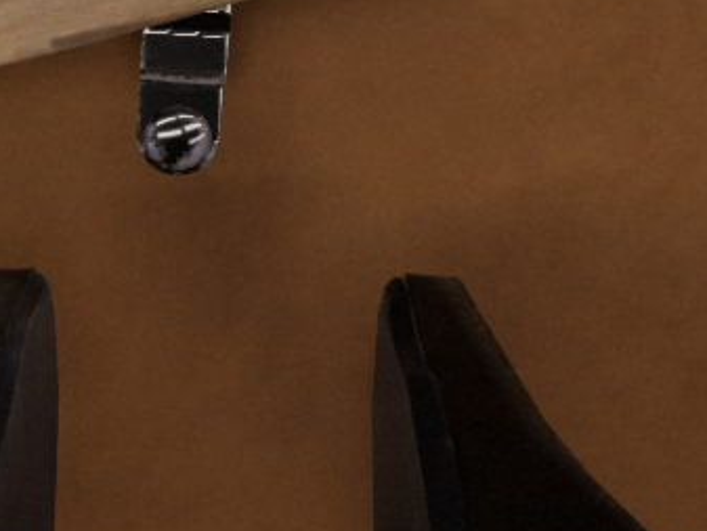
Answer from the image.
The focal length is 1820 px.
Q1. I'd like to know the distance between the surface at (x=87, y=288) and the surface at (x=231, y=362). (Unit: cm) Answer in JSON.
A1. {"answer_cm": 1.6}

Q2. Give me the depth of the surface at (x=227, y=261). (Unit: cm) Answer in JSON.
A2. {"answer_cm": 17.0}

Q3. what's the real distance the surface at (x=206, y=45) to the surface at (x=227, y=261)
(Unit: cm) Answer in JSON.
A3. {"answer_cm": 2.3}

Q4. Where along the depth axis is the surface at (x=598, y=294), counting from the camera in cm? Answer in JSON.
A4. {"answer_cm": 17.4}

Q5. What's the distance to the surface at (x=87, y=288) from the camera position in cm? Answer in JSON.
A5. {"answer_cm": 17.0}

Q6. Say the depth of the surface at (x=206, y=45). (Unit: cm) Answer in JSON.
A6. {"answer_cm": 15.7}

